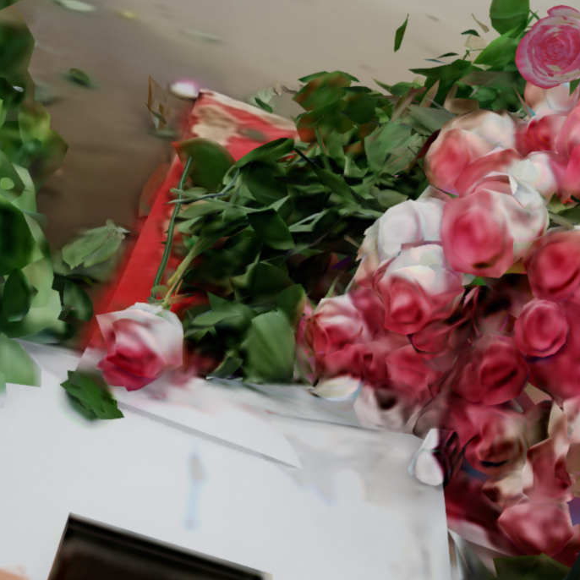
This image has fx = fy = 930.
Measured from the camera, the single rose at (130, 338) is 51 centimetres away.
Measured from the camera, the point at (520, 297) is 52 centimetres away.
The point at (10, 95) has a depth from the camera of 63 centimetres.
Depth-wise, of the point at (136, 560) and the point at (254, 174), the nearer is the point at (136, 560).
Comparing the point at (528, 189) with the point at (520, 106), the object at greater depth is the point at (520, 106).
Seen from the camera, the point at (431, 445) lies at a depth of 50 centimetres.
